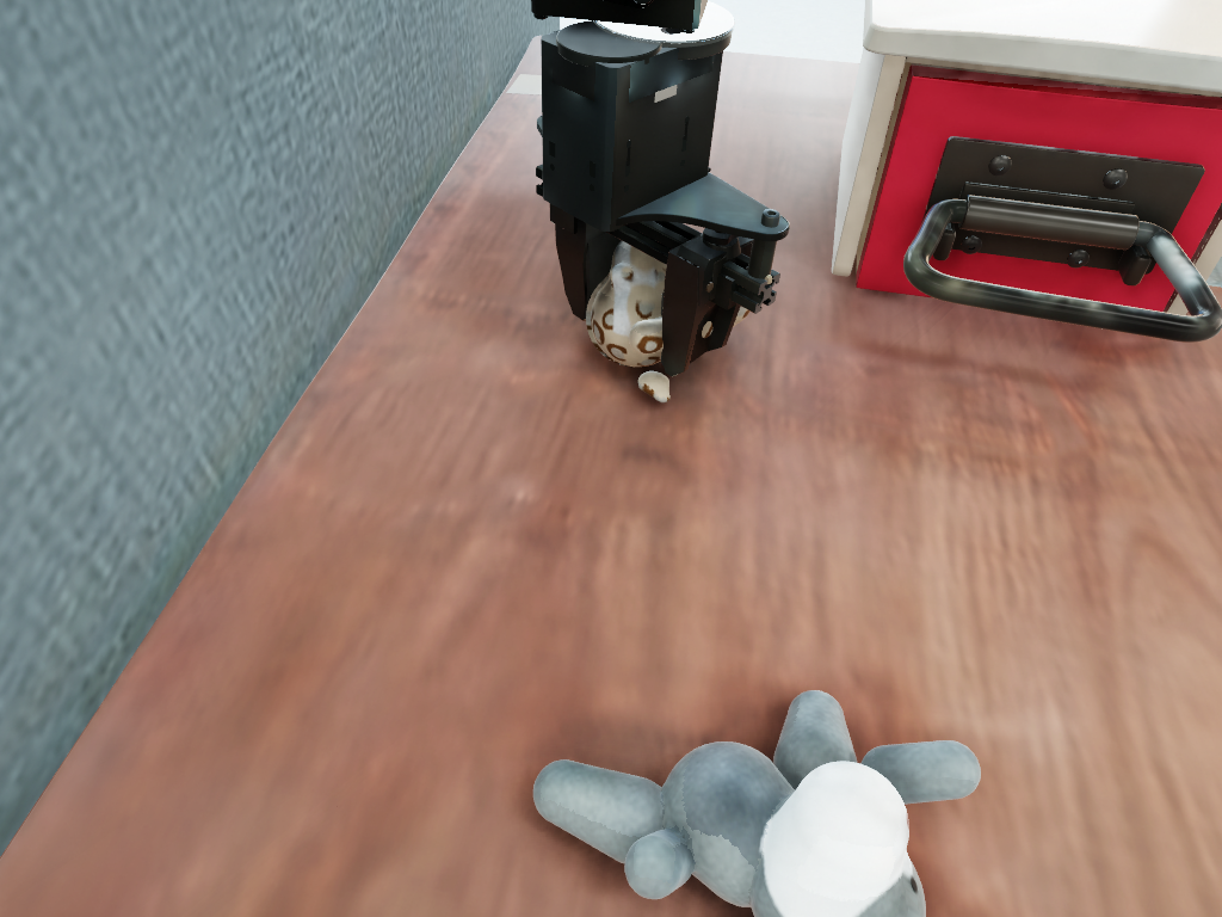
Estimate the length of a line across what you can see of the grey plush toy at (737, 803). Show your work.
Real size ≈ 7.9 cm
Edges: (534, 803), (917, 803)
Size in the image = 917 − 534 = 383 px
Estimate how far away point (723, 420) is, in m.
0.297
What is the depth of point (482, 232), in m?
0.381
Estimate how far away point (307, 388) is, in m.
0.303
